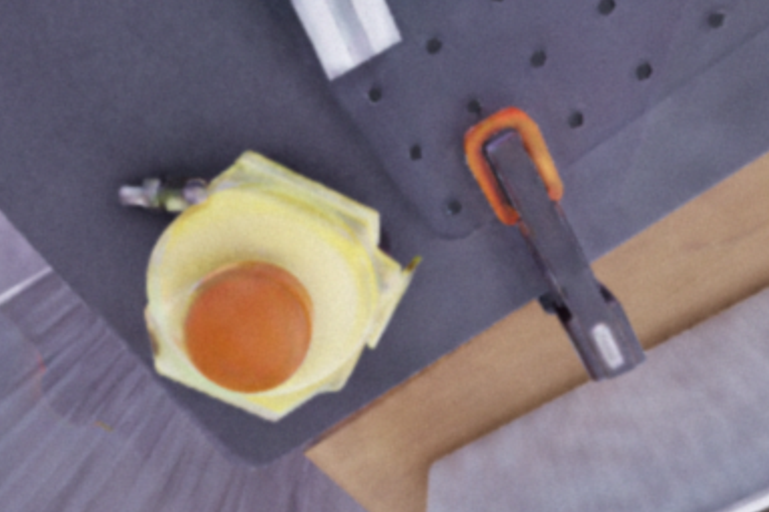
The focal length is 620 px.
10 centimeters: is the emergency stop button wider than that? Return JSON. Answer: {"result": false}
how far between the emergency stop button at 229,282 and the clamp at 521,169
Report lengths in cm. No need to be exact. Return JSON. Answer: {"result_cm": 11}
The clamp is how far from the camera, in cm? No need to be exact. Return JSON. Answer: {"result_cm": 21}
